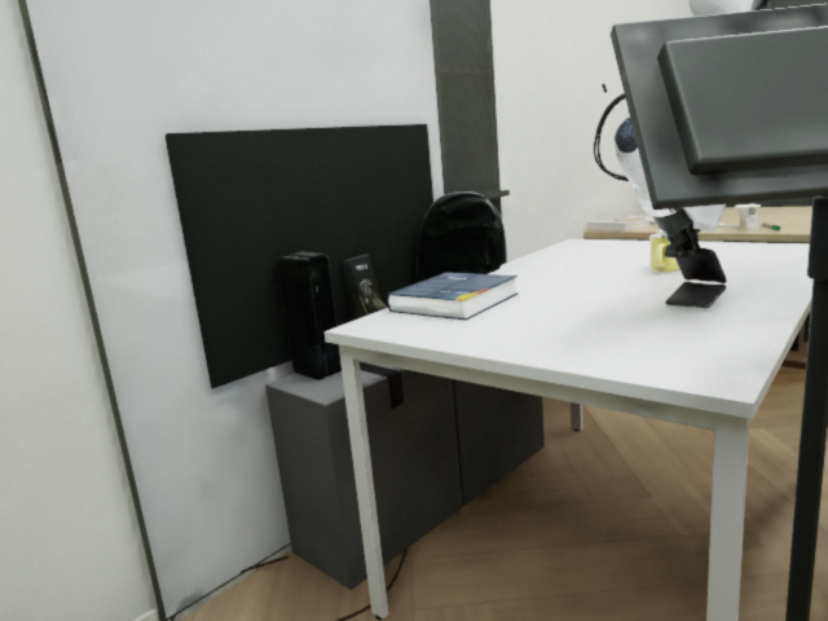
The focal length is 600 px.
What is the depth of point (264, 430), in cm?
162.3
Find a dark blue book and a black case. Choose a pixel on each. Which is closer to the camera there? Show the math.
Dark blue book: at (452, 286), depth ≈ 136.9 cm
Black case: at (303, 316), depth ≈ 154.7 cm
Comparison: 136.9 < 154.7
Answer: dark blue book
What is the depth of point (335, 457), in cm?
146.2
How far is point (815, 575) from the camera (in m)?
1.46
